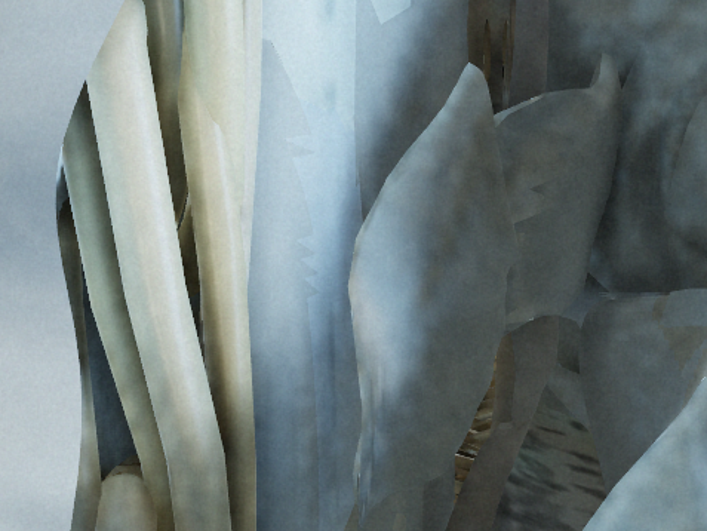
Question: Work out which of the surface at (x=349, y=110) and the surface at (x=676, y=466) is closer to the camera.
Answer: surface at (x=676, y=466)

Question: How far back from the lens is the surface at (x=601, y=330) (cm)? Digits only.
Answer: 29.5

Question: I'm wondering how far the surface at (x=349, y=110) is from the surface at (x=553, y=233). Report lengths in cm. Digits only.
Answer: 11.1

